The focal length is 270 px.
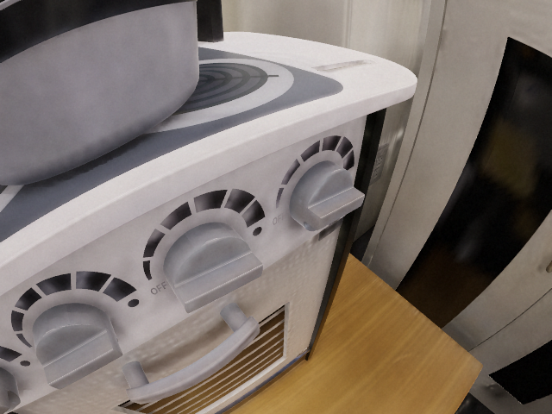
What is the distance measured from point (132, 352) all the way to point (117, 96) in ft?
0.464

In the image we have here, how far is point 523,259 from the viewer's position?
0.376m

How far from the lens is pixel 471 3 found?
0.267 meters

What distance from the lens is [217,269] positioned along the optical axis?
0.110 m

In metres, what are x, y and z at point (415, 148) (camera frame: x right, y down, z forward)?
(0.287, -0.120, 0.505)

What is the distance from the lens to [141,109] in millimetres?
76

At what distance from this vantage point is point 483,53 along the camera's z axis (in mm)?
301

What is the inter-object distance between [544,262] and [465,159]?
0.883 feet

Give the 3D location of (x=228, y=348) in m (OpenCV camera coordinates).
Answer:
(-0.028, 0.084, 0.146)

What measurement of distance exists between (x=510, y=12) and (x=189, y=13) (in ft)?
1.531

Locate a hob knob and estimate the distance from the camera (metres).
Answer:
(316, 210), 0.132 metres

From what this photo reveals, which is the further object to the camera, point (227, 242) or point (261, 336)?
point (261, 336)

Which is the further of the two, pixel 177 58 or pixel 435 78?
pixel 435 78

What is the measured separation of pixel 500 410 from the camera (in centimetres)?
50.0

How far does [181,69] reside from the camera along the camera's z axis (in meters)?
0.087

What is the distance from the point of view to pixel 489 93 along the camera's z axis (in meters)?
0.327

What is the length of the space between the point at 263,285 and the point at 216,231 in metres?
0.090

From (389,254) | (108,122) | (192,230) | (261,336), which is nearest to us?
(108,122)
